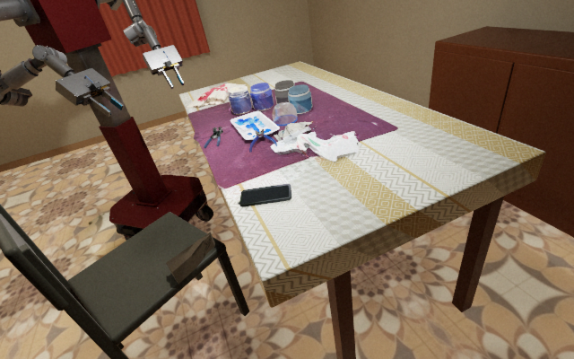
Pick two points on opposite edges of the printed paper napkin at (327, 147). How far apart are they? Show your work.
Real size ≈ 22.5 cm
Edges: (296, 149), (357, 146)
Size in pixels = √((357 - 296)² + (149 - 146)²) = 61 px
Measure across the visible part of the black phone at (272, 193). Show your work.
Real size ≈ 15.9 cm
Edges: (240, 198), (291, 191)
Size in pixels = √((291 - 240)² + (198 - 191)²) = 51 px
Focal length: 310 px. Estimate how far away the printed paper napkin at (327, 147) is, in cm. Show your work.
Distance = focal length × real size / size in pixels = 310 × 22.5 / 61 = 114.3 cm
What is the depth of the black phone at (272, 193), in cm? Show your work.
Distance = focal length × real size / size in pixels = 310 × 15.9 / 51 = 96.6 cm
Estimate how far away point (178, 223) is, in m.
1.44
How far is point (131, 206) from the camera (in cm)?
194.1
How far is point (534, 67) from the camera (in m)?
1.48
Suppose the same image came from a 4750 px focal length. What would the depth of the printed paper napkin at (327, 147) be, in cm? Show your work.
Distance = focal length × real size / size in pixels = 4750 × 22.5 / 61 = 1752.0 cm
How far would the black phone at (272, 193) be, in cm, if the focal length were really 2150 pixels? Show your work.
Distance = focal length × real size / size in pixels = 2150 × 15.9 / 51 = 670.3 cm
